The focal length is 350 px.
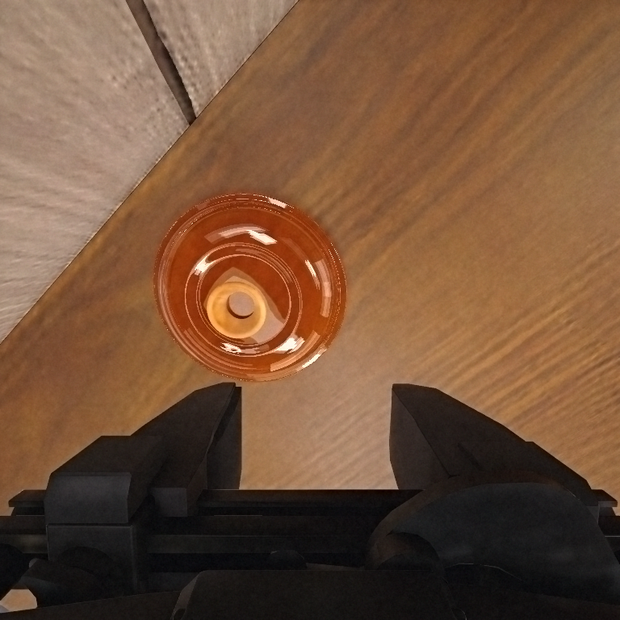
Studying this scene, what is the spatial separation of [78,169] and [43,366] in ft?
0.395

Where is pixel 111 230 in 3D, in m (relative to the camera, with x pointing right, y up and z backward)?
(-0.089, 0.036, -0.157)

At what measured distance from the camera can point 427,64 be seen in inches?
5.17

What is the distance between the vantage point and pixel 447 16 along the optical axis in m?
0.126

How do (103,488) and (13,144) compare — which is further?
(13,144)

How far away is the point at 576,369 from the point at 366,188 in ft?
0.425

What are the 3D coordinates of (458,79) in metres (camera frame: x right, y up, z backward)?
(0.056, 0.087, -0.132)

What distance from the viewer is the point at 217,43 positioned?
0.112m

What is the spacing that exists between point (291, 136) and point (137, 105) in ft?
0.188

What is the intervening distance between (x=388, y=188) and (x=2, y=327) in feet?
0.612

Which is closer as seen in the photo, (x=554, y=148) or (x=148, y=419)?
(x=554, y=148)

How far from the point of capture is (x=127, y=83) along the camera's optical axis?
9.5 centimetres

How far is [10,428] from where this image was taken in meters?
0.195

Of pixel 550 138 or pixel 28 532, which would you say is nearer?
pixel 28 532

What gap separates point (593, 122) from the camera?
134mm

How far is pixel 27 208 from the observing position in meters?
0.106

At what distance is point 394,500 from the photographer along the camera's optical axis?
2.30 inches

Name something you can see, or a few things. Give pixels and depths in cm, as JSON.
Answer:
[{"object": "orange transparent lid", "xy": [253, 295], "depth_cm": 13.5}]
